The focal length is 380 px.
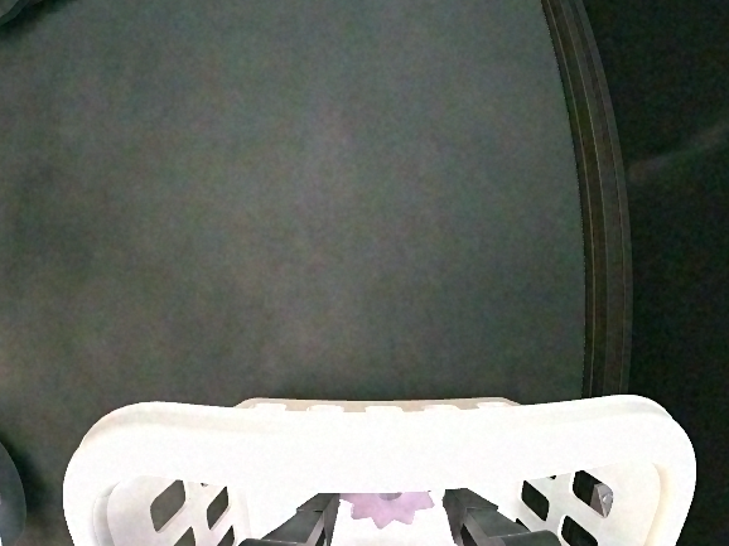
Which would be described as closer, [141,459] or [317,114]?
[141,459]

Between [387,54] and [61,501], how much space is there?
366 millimetres

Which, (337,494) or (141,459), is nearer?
(141,459)

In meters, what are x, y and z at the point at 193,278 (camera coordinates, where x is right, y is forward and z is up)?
(-0.088, 0.185, -0.002)

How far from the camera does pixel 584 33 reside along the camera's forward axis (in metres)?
0.18

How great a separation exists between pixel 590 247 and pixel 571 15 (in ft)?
0.48

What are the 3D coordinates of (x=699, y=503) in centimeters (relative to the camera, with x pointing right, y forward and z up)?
(15.7, 10.7, -10.7)

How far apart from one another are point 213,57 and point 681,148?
25.1 cm

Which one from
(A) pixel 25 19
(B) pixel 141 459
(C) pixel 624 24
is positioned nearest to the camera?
(B) pixel 141 459

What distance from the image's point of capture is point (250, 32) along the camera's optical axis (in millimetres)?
186

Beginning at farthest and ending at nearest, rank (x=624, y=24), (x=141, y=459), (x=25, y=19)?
(x=25, y=19) → (x=624, y=24) → (x=141, y=459)

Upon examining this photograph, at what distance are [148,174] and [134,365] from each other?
0.347 feet

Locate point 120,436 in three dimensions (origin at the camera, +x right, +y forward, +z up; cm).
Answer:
(-5.8, 7.2, -3.8)

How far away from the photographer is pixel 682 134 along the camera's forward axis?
0.13 metres

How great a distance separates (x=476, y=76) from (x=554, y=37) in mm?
71

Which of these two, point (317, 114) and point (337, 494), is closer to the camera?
point (337, 494)

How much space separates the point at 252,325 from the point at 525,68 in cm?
21.2

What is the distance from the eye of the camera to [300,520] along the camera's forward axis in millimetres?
129

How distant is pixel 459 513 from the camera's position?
138 mm

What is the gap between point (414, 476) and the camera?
0.07m

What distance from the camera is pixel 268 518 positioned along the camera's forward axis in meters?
0.18

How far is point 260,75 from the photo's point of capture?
187mm

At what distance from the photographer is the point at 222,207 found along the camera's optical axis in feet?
0.61
